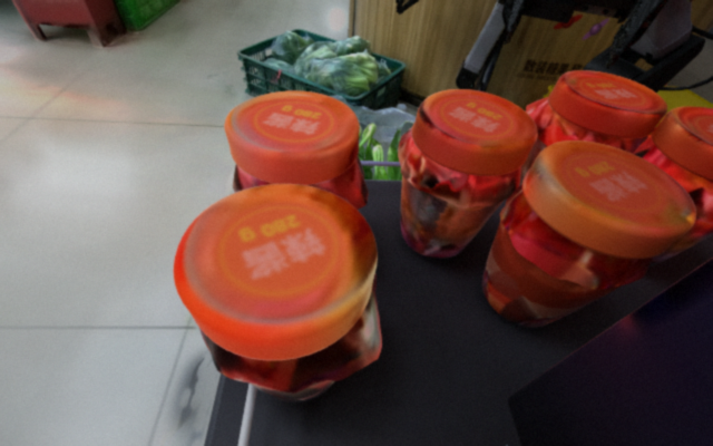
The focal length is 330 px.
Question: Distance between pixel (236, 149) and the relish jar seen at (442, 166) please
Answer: around 13.7 centimetres

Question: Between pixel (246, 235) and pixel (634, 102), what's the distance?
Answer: around 32.0 centimetres

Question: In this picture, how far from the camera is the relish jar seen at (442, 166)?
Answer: around 23.2 centimetres

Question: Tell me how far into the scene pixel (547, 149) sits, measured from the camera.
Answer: around 21.2 centimetres

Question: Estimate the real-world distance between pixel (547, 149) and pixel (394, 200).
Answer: around 17.6 centimetres

